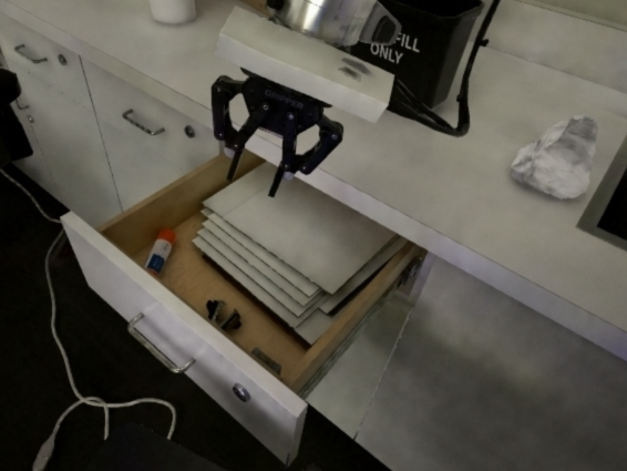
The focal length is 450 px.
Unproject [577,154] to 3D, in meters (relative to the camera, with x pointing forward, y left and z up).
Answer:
(0.619, -0.345, 0.106)

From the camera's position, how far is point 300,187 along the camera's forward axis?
32.28 inches

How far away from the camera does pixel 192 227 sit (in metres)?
0.765

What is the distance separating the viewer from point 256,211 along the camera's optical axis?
76.6cm

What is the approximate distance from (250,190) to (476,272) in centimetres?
40.7

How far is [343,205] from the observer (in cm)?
79.8

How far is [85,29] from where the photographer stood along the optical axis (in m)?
0.907

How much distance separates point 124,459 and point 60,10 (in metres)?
0.958

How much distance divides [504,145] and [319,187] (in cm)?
30.9

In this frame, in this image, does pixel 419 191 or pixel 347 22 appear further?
pixel 419 191

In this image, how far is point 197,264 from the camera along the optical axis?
71.1cm

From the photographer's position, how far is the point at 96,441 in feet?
3.820

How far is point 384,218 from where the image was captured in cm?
63.3

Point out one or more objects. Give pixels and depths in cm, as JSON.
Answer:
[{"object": "cupboard door", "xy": [85, 155], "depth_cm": 123.3}, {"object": "crumpled white paper", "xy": [550, 169], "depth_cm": 62.5}, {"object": "glue stick", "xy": [153, 266], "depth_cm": 66.6}]

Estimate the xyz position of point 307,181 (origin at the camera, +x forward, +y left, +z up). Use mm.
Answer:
(688, 10, 82)

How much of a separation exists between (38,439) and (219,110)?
1.153 meters

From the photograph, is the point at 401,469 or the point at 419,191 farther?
the point at 401,469

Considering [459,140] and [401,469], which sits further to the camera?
[401,469]
